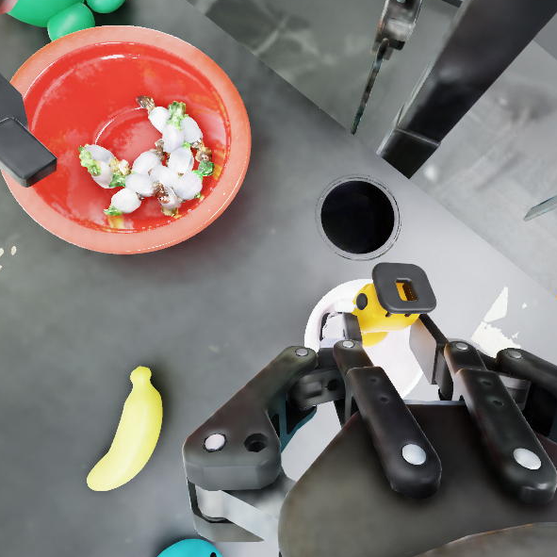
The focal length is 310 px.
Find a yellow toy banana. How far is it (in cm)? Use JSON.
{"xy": [146, 416], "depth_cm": 23.4}
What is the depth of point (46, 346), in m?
0.254
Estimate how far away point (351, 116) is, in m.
1.087
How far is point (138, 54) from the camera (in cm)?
24.4
